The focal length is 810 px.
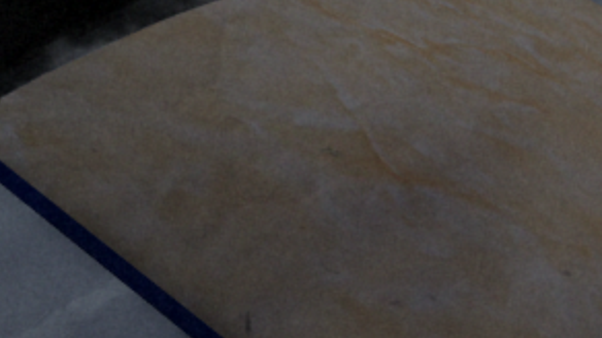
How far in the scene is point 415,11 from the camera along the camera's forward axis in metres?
0.387

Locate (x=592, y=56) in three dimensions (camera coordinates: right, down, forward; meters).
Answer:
(0.150, -0.058, 0.404)

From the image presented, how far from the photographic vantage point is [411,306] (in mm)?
233

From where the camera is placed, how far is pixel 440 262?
25.0 centimetres

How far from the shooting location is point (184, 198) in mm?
243

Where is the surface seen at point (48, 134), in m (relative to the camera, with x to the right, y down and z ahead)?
(-0.075, -0.010, 0.249)

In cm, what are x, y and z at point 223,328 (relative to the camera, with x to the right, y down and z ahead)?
(-1.9, 4.0, 21.0)

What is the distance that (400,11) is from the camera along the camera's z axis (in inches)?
15.07

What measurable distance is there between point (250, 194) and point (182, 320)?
0.059 metres

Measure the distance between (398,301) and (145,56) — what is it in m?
0.130

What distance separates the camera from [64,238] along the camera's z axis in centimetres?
21.4

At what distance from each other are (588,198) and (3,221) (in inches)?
8.01

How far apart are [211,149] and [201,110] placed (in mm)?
21

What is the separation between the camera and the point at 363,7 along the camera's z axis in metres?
0.375

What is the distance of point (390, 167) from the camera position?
0.282 meters

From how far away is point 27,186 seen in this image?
22.3cm
